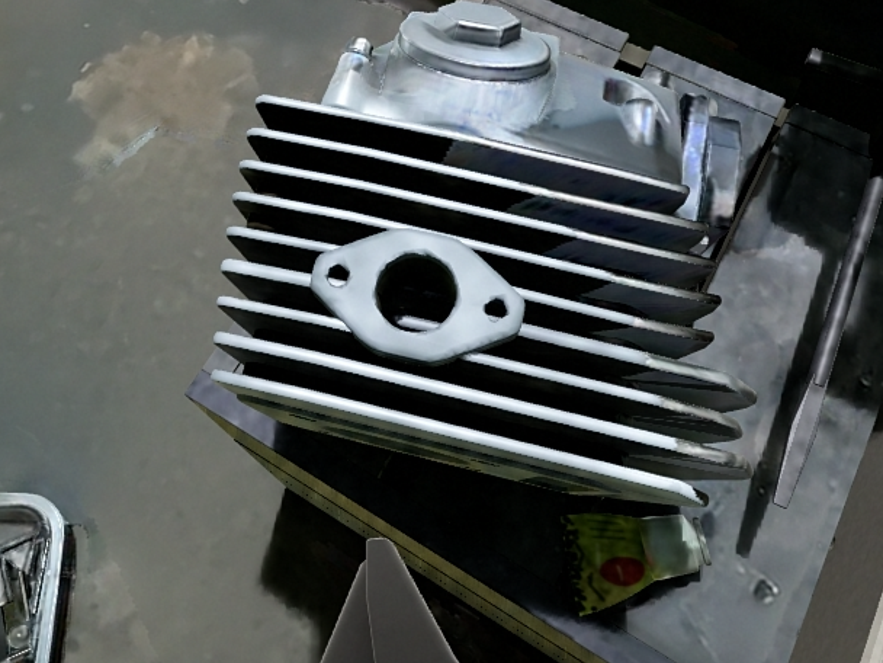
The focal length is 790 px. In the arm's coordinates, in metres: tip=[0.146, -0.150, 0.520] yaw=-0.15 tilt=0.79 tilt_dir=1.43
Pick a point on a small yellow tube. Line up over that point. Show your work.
Small yellow tube: pixel (610, 561)
Where the gripper would land: (402, 593)
Gap right in the picture ≈ 0.086 m
Gap up in the picture ≈ 0.005 m
Picture right, in the arm's axes = (cos(yaw), sin(yaw)) = (cos(-0.15), sin(-0.15)) = (0.989, -0.149)
Picture up, in the arm's axes = (-sin(yaw), cos(yaw)) = (0.149, 0.989)
Move = gap right × picture right + gap up × picture up = 0.086 × (0.989, -0.149) + 0.005 × (0.149, 0.989) = (0.086, -0.008) m
Goal = tip + move = (0.146, -0.150) + (0.086, -0.008) = (0.232, -0.158) m
Length of the move = √(0.086² + (-0.008)²) = 0.086 m
Already lined up (within 0.02 m)? 0.086 ≥ 0.02, so no
